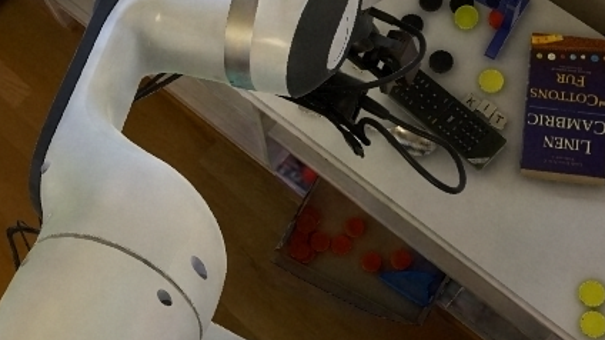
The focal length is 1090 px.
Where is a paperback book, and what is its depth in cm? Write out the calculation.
Pixel: (554, 113)
Edges: (562, 181), (575, 37)
Apparent span = √((575 - 562)² + (181 - 37)²) = 145 px
Actual span ≈ 19.5 cm
Depth = focal length × actual span / apparent span = 1090 × 19.5 / 145 = 146.6 cm
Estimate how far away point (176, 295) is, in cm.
57.6
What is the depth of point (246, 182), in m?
2.109
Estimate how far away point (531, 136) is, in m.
1.394
